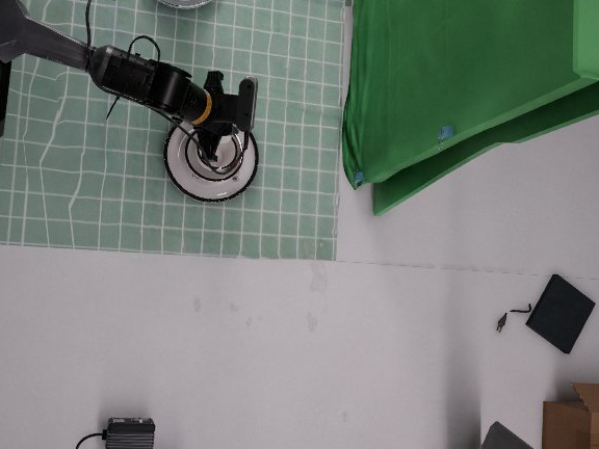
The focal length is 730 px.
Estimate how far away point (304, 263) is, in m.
1.500
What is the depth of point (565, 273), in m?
1.701
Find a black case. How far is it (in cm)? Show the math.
Pixel: (568, 320)
Edges: (546, 339), (575, 287)
Apparent size = sqrt((575 - 546)**2 + (339 - 287)**2) = 60 px
Real size ~ 14.1 cm
Distance from the camera = focal length * real size / apparent size = 730 * 14.1 / 60 = 171.6 cm
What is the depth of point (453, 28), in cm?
113.3
